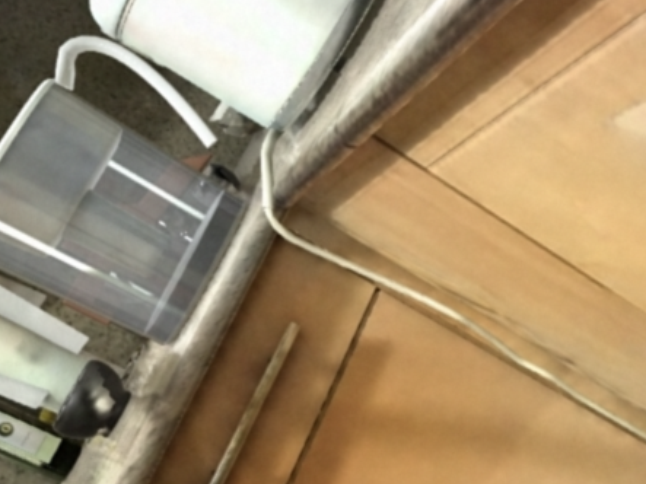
**Which has more distance from the camera: the labelled bottle at (25,442) or the small black dome at (92,387)?**
the labelled bottle

**Farther one, the spot at (451,70) or the spot at (464,407)?**
the spot at (464,407)

**How far does the water filter pitcher at (85,244) lie from the point of view of this shot?**
around 98.0 cm

**Please report the distance between the lens and the spot at (34,451).**
around 132.9 cm

